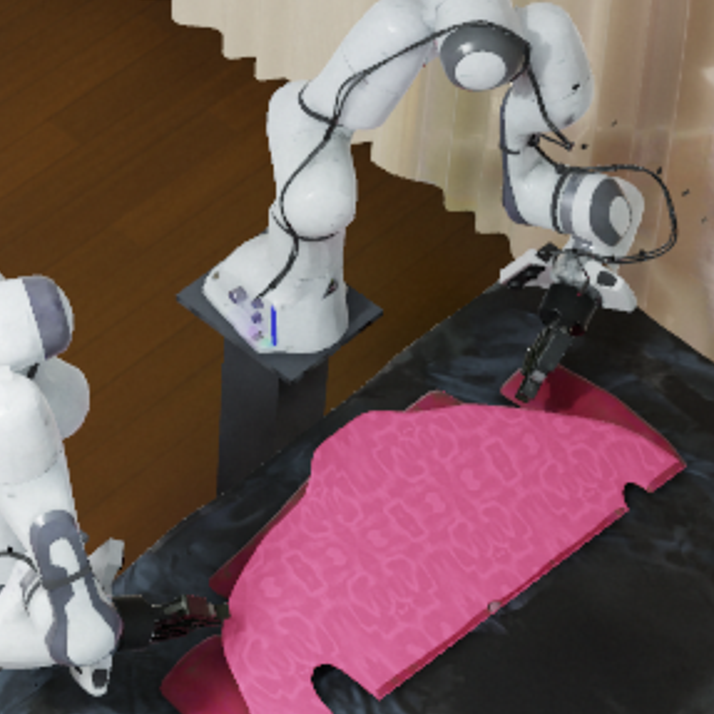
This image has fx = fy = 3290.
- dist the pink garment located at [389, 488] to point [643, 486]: 38 cm
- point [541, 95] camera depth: 448 cm
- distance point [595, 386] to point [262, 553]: 62 cm
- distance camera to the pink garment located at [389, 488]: 459 cm
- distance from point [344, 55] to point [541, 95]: 27 cm
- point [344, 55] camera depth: 447 cm
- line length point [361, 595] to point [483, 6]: 82 cm
